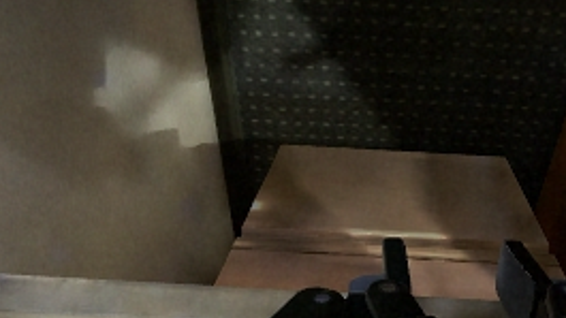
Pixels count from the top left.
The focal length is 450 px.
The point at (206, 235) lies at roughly 752 mm from the camera.
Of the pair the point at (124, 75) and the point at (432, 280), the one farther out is the point at (124, 75).
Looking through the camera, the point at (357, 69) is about 804 mm away.
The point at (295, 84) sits 839 mm from the camera.
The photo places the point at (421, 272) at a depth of 461 mm.
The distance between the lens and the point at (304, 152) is 761 mm.
